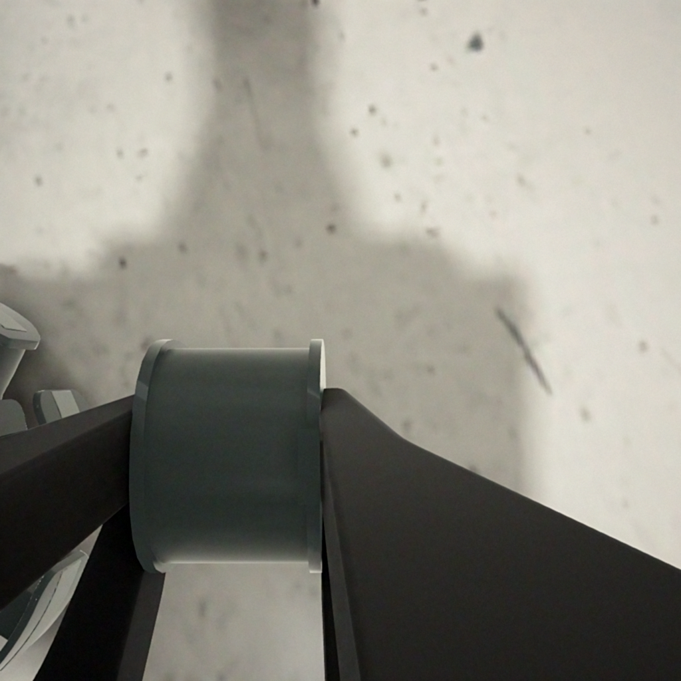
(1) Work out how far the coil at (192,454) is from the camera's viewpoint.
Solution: ~7.9 cm
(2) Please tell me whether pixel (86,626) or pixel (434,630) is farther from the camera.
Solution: pixel (86,626)
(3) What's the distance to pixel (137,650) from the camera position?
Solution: ~8.3 cm
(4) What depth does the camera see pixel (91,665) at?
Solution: ~7.7 cm
